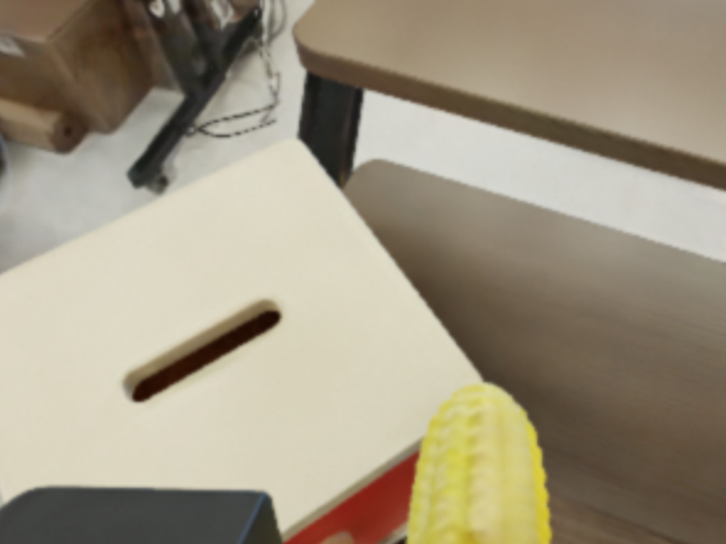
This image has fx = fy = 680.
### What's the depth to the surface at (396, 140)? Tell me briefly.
The camera is separated from the surface at (396, 140) by 140.1cm.

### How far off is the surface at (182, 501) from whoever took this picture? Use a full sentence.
Seen from the camera, the surface at (182, 501) lies at a depth of 5.3cm.

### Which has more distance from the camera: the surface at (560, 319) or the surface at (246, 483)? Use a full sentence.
When the surface at (246, 483) and the surface at (560, 319) are compared by camera distance, the farther is the surface at (560, 319).

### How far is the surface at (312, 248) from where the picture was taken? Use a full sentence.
The range from the camera to the surface at (312, 248) is 27.7cm.

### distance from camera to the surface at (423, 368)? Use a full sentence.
The range from the camera to the surface at (423, 368) is 24.3cm.

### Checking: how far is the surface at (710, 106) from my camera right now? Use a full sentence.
As far as I can tell, the surface at (710, 106) is 26.8cm from the camera.

